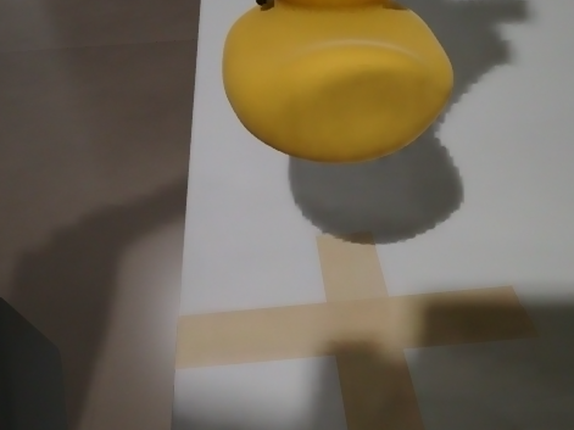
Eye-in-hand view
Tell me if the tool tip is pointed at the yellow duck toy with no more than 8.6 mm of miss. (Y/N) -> N
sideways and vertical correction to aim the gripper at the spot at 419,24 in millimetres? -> right by 26 mm / up by 38 mm
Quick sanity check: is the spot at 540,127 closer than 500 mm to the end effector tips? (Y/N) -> Y
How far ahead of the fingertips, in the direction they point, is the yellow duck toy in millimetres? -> 116 mm
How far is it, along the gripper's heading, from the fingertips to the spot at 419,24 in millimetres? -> 160 mm
